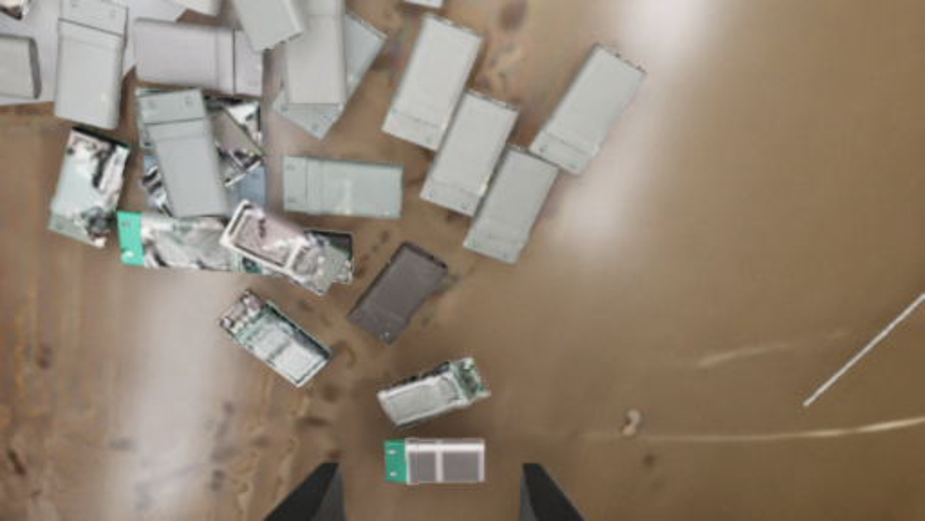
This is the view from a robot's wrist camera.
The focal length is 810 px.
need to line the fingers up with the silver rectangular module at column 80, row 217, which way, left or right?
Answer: left
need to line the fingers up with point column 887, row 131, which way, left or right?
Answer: right
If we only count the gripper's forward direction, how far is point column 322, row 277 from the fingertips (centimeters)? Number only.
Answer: 0.5
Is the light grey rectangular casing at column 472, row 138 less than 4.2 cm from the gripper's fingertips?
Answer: nope
